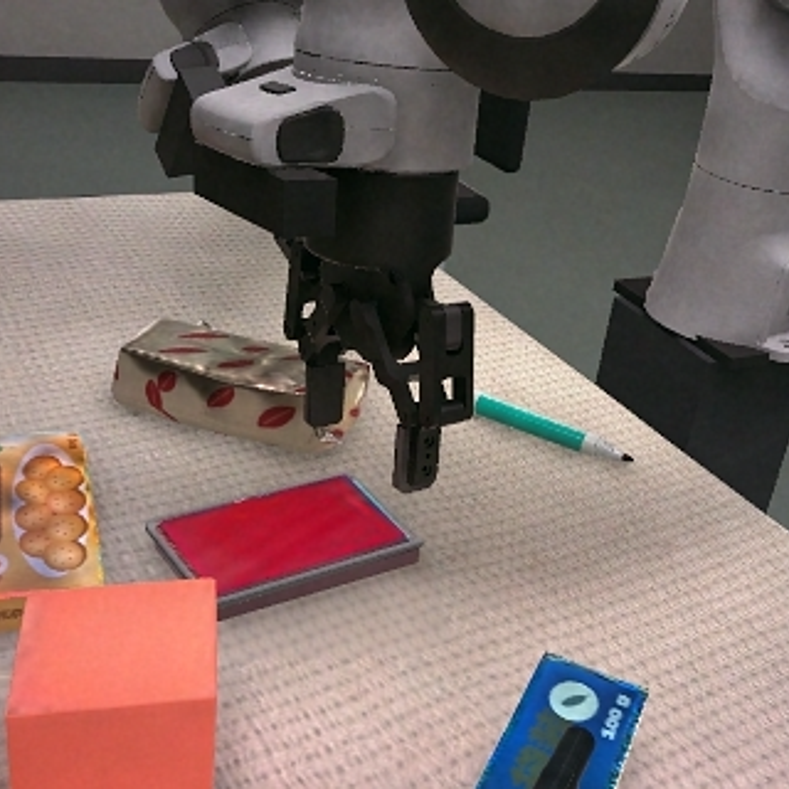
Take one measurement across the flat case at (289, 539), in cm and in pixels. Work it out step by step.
Physical size ≈ 12.8 cm
Edge pixels: (175, 572), (393, 510)
Size in pixels = √((393 − 175)² + (572 − 510)²) = 227 px
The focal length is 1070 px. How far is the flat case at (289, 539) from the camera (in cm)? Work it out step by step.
Depth = focal length × physical size / size in pixels = 1070 × 12.8 / 227 = 60.3 cm
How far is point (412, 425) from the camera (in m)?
0.53
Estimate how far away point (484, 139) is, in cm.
188.9
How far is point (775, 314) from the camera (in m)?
0.93
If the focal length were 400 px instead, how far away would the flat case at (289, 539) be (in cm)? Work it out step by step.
Depth = focal length × physical size / size in pixels = 400 × 12.8 / 227 = 22.6 cm
